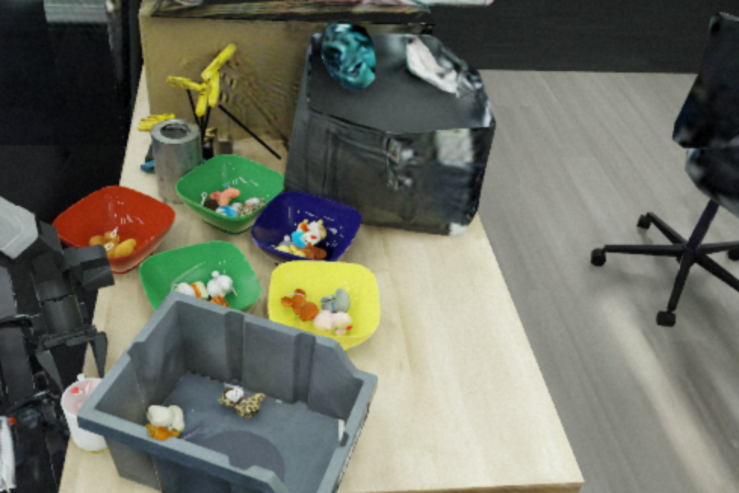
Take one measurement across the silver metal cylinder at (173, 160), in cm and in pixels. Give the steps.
Physical size ≈ 10.1 cm
Edge pixels: (154, 162), (202, 159)
Size in the image = √((202 − 154)² + (162 − 159)²) = 48 px
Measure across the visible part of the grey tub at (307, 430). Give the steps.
Physical size ≈ 36.3 cm
Edge pixels: (110, 368), (350, 457)
Size in the image = √((350 − 110)² + (457 − 368)²) = 256 px
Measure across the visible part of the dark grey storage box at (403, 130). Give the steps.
Physical size ≈ 39.2 cm
Edge pixels: (294, 112), (491, 145)
Size in the image = √((491 − 294)² + (145 − 112)²) = 200 px
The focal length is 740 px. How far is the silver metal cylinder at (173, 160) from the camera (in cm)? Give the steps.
Distance from the camera = focal length × physical size / size in the image = 740 × 10.1 / 48 = 155.7 cm
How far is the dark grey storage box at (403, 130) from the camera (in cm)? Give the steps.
Distance from the camera = focal length × physical size / size in the image = 740 × 39.2 / 200 = 145.0 cm
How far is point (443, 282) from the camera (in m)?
1.500
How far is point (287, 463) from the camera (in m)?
1.141
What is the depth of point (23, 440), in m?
1.186
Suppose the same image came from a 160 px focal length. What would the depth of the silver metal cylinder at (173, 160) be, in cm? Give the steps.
Distance from the camera = focal length × physical size / size in the image = 160 × 10.1 / 48 = 33.7 cm
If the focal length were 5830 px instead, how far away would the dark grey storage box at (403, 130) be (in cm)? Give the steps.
Distance from the camera = focal length × physical size / size in the image = 5830 × 39.2 / 200 = 1142.7 cm
